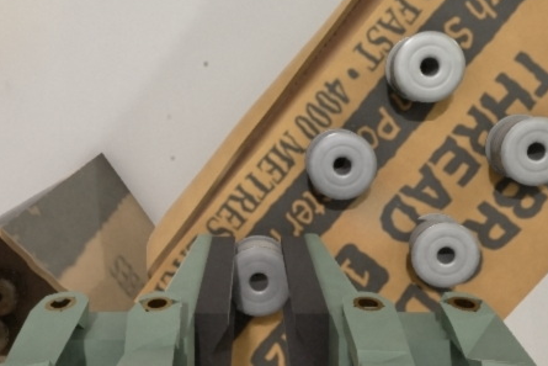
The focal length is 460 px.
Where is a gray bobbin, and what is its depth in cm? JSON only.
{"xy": [521, 142], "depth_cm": 14.4}
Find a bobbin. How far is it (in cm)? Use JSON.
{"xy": [9, 291], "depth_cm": 24.6}
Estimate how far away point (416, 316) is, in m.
0.098
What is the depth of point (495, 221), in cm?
15.8
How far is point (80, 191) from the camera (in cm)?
21.1
